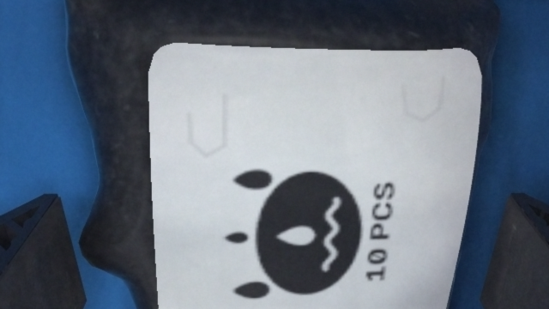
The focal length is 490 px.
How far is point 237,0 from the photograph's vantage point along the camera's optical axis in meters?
0.08

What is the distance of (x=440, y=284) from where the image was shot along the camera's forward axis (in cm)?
9.3

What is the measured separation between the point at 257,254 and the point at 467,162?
0.131 feet

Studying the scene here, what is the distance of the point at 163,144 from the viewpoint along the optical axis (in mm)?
78

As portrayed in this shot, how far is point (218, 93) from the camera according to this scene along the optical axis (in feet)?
0.25

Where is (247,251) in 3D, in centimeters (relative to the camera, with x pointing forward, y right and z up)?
(8.6, -0.5, -1.7)

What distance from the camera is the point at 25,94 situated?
0.314 feet

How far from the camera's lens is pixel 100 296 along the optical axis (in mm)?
117

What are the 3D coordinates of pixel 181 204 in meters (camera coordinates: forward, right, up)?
(0.081, -0.015, -0.008)

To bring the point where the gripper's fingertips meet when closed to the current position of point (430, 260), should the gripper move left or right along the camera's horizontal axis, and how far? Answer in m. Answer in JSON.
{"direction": "right", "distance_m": 0.027}

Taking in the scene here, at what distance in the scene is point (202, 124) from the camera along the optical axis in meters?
0.08

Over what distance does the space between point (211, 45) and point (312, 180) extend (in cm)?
2.8

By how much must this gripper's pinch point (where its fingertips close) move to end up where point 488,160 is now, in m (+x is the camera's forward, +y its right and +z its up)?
(0.001, 0.044, 0.011)

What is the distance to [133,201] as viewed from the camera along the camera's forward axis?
0.08 meters

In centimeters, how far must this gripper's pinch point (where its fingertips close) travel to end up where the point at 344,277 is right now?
2.2

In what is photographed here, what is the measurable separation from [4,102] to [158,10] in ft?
0.13

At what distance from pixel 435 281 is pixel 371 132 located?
3.3 centimetres

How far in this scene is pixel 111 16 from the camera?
77mm

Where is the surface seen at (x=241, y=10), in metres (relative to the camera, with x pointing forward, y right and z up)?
(0.079, -0.005, 0.023)
